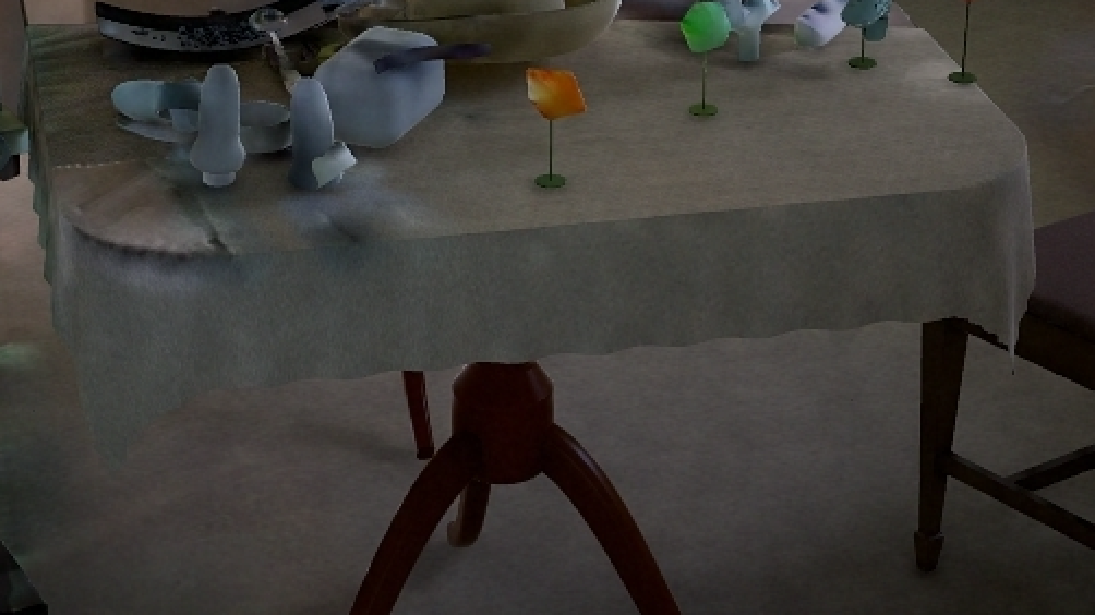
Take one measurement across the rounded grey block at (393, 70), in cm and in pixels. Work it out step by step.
Physical span ≈ 11.2 cm
Edge pixels: (363, 33), (429, 112)
Span in pixels = sqrt((429 - 363)^2 + (112 - 33)^2) = 103 px
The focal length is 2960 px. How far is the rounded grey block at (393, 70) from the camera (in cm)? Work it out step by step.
Depth = focal length * physical span / span in pixels = 2960 * 11.2 / 103 = 321.9 cm
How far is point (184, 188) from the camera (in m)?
3.02
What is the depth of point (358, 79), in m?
3.07
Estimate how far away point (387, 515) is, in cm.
392.3
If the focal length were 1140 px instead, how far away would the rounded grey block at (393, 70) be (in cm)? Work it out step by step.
Depth = focal length * physical span / span in pixels = 1140 * 11.2 / 103 = 124.0 cm
